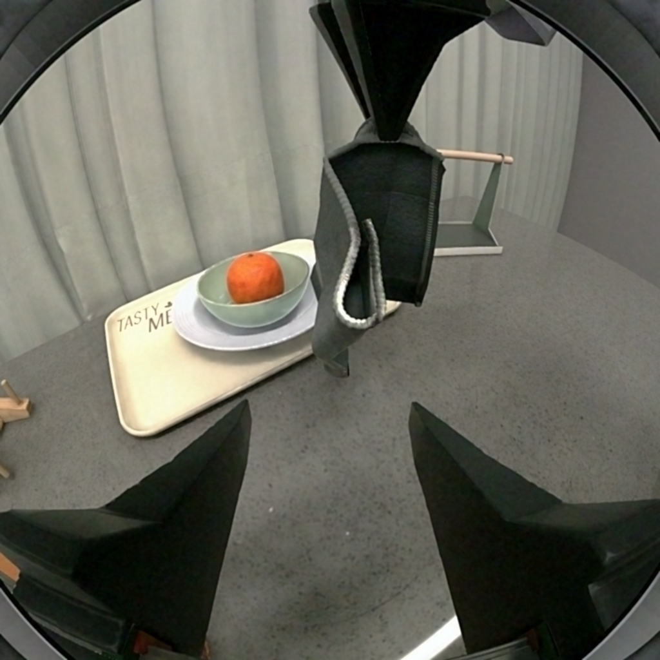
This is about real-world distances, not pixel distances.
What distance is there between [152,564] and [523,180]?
1.499m

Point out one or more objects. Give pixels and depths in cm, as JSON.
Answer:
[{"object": "grey-green cup rack", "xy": [464, 232], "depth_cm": 61.6}, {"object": "dark grey cloth", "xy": [352, 278], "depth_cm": 16.5}, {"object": "wooden dish rack", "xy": [13, 408], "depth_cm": 27.8}]

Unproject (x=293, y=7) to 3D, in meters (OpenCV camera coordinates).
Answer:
(-0.063, -0.558, 0.367)

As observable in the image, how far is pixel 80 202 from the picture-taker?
36.7 centimetres

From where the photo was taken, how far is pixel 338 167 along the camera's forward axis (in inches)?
6.27

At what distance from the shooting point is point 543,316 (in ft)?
1.361

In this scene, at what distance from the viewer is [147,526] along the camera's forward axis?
0.044 meters

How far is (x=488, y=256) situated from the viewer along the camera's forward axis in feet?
1.838

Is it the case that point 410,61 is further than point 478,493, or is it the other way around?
point 410,61

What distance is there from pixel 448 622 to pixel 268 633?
0.418 feet

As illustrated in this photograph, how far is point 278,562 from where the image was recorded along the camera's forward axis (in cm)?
20.2

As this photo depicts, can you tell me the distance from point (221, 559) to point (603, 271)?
2.608 feet

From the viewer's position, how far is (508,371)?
0.340 m

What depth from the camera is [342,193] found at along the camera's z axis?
13.8cm

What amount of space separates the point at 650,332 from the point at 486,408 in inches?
15.95

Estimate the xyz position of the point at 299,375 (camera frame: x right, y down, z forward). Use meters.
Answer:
(-0.033, 0.049, 0.353)

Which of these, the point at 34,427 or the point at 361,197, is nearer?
the point at 361,197

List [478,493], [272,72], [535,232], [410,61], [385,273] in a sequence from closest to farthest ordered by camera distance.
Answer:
1. [478,493]
2. [410,61]
3. [385,273]
4. [272,72]
5. [535,232]
